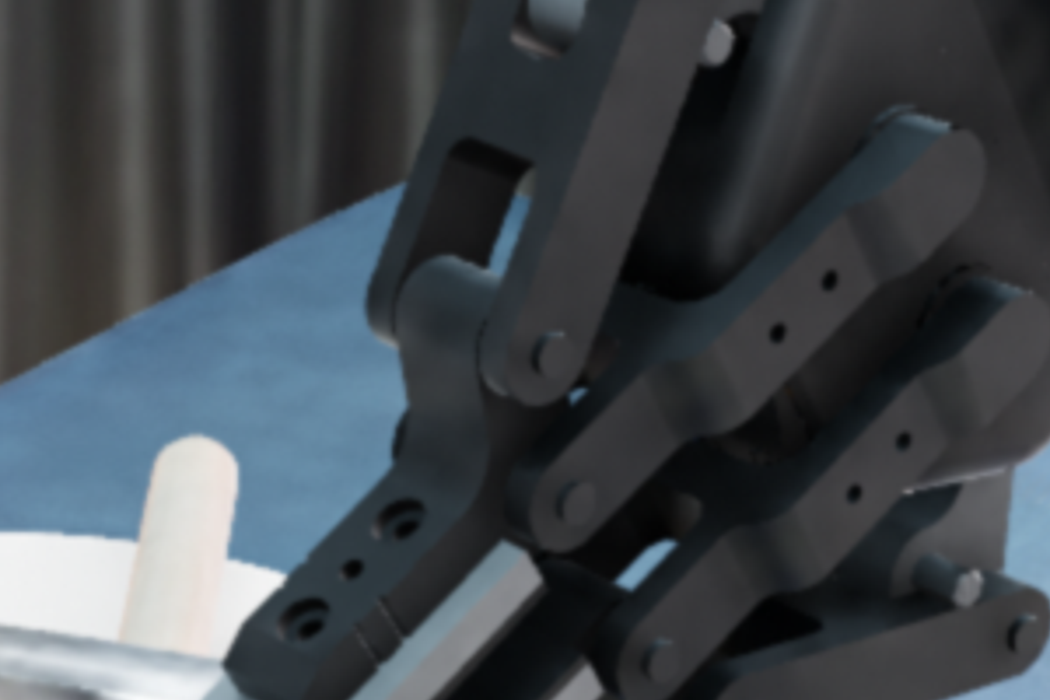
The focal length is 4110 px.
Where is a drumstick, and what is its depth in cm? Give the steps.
Position in the image: (187, 544)
Edges: (140, 536), (227, 551)
Size in the image = sqrt((227 - 140)**2 + (551 - 536)**2) = 88 px
Actual size ~ 1.5 cm
Distance from the camera = focal length * actual size / size in the image = 4110 * 1.5 / 88 = 70.1 cm
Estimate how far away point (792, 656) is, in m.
0.489
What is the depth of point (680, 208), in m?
0.464
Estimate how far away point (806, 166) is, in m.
0.463
